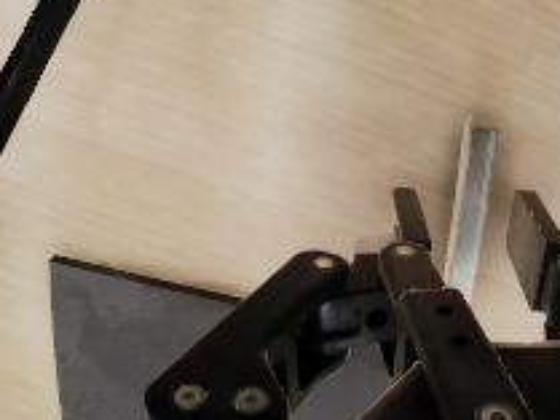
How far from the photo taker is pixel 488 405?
73 millimetres

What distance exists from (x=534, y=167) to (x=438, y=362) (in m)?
0.110

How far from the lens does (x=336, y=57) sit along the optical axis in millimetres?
163

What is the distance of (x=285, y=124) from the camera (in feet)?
0.571

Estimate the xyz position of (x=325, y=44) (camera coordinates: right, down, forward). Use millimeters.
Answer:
(13, -50, 162)

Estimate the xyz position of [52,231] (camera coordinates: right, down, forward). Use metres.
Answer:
(-0.088, 0.008, 0.203)

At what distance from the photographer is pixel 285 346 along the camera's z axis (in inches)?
4.10

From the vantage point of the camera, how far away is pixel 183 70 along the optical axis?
17.1 centimetres

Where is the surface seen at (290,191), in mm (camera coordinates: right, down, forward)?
(4, -6, 184)

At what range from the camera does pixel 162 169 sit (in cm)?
18.6

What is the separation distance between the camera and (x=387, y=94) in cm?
16.6

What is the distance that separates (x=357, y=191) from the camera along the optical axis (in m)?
0.181

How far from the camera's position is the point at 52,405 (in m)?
0.248
